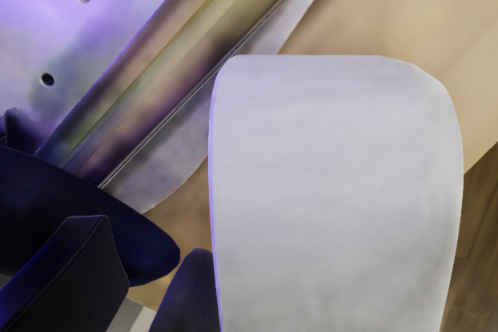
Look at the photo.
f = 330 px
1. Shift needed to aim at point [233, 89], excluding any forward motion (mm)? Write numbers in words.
twenty-one millimetres to the left, twenty-eight millimetres up
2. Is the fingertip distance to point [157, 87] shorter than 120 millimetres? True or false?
true
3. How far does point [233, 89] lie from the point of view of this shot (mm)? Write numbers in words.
eighty-one millimetres
